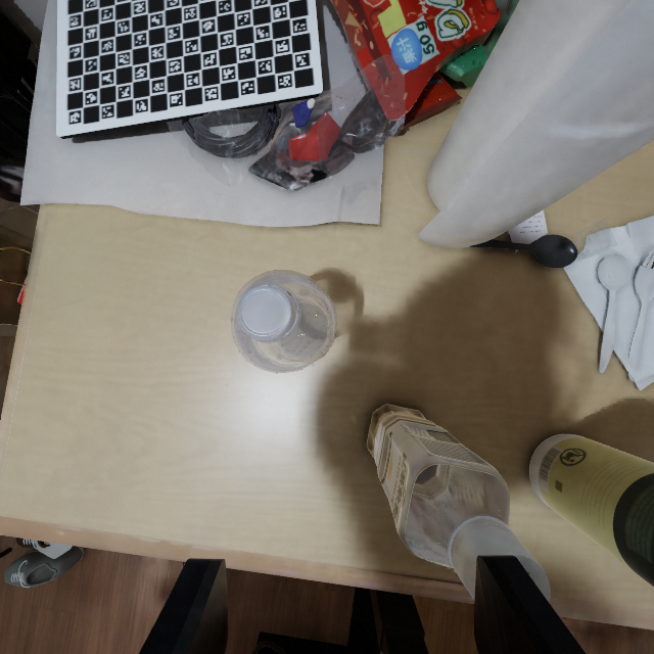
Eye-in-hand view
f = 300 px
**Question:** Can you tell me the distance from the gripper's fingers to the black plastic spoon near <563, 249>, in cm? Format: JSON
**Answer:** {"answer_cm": 40.3}

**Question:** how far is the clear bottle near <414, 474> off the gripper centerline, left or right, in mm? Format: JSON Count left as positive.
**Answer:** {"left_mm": -45}

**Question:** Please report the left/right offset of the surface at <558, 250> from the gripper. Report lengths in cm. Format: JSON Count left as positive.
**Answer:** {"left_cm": -25.5}

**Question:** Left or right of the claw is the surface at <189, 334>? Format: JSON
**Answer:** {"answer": "left"}

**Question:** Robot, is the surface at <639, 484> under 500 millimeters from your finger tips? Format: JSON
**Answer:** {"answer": true}

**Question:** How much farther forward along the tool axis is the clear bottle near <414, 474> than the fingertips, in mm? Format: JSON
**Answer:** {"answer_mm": 104}

